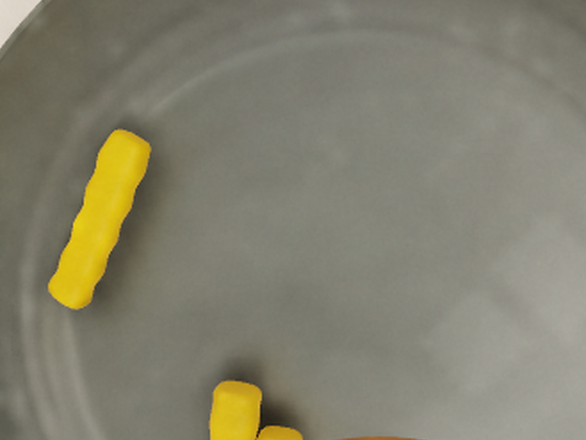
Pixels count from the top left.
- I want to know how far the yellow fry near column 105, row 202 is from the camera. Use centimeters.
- Approx. 17.6 cm.
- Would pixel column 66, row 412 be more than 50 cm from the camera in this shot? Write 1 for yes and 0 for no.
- 0
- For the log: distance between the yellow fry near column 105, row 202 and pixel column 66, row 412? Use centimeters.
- Approx. 7.4 cm.
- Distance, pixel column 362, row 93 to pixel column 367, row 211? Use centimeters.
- Approx. 3.2 cm.
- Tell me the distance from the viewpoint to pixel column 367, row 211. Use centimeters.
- Approx. 17.5 cm.
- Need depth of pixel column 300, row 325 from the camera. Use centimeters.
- Approx. 18.2 cm.
